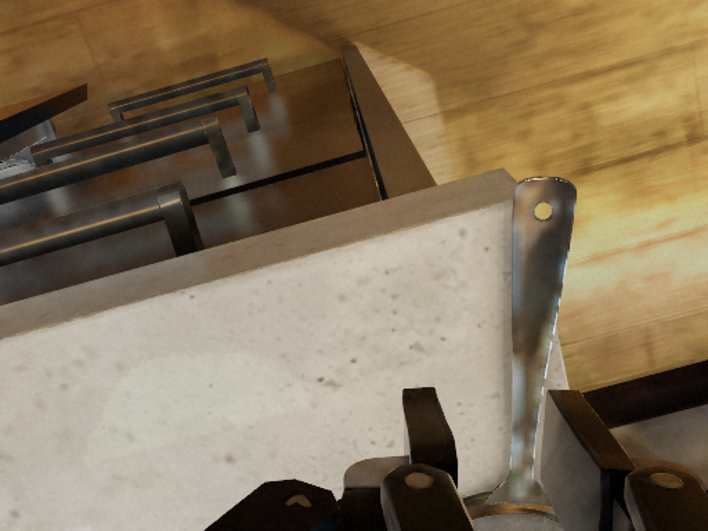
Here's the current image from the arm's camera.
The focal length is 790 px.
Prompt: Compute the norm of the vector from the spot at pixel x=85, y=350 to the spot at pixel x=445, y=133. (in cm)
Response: 95.2cm

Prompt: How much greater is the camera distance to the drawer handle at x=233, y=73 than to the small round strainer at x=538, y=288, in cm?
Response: 57.3cm

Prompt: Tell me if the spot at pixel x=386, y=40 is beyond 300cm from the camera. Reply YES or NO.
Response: NO

